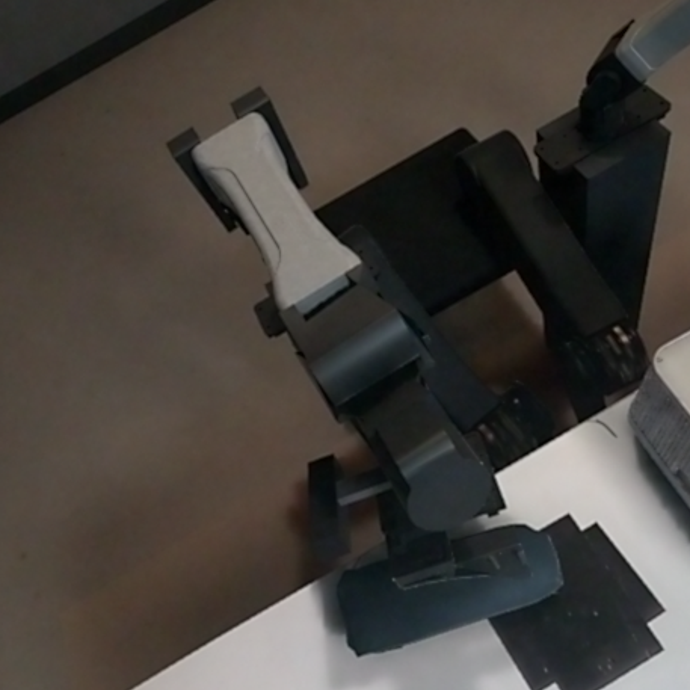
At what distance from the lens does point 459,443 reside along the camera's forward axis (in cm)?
38.4

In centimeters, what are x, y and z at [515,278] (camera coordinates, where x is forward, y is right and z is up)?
(168.2, 47.2, 18.2)

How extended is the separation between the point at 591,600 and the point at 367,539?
919mm

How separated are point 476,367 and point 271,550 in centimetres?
69.6

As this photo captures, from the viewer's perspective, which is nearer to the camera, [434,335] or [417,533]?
[417,533]

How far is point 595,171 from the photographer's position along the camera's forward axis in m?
0.91

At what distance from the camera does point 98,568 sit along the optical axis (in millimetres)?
1623

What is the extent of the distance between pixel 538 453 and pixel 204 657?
0.42 meters

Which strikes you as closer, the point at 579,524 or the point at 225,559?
the point at 579,524

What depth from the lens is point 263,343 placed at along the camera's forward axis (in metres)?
1.84

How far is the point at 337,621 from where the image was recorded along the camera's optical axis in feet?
2.04

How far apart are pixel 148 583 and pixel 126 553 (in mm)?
118

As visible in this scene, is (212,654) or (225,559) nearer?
(212,654)

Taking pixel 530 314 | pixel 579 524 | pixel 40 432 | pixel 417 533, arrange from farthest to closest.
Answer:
pixel 40 432 > pixel 530 314 > pixel 579 524 > pixel 417 533

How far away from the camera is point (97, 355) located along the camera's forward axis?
2.04 m

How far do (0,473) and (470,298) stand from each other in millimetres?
1515

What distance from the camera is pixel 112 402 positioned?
6.275 ft

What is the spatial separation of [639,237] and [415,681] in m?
0.85

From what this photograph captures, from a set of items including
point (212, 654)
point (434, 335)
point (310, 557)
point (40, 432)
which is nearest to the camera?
point (212, 654)

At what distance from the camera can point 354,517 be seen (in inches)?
57.93

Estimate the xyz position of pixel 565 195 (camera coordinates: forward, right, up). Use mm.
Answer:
(1003, 362, 244)

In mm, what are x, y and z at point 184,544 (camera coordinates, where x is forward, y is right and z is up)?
(1579, -414, -518)

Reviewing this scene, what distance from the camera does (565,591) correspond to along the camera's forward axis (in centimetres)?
56.9
